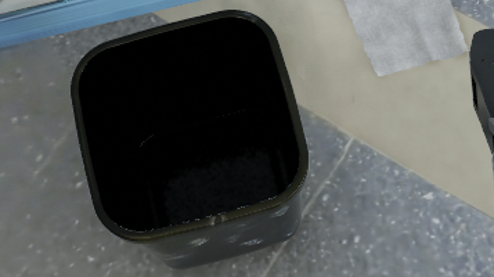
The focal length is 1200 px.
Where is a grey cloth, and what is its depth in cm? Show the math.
Location: (390, 0)
Edge pixels: (357, 32), (450, 1)
Size in pixels = √((450 - 357)² + (32 - 1)²) = 98 px
Real size ≈ 11.8 cm
Distance = focal length · real size / size in pixels = 1200 · 11.8 / 98 = 144.5 cm
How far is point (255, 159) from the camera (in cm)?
141.8
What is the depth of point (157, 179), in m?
1.429
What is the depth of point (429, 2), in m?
1.461
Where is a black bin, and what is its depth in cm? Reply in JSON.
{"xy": [224, 94], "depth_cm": 140.3}
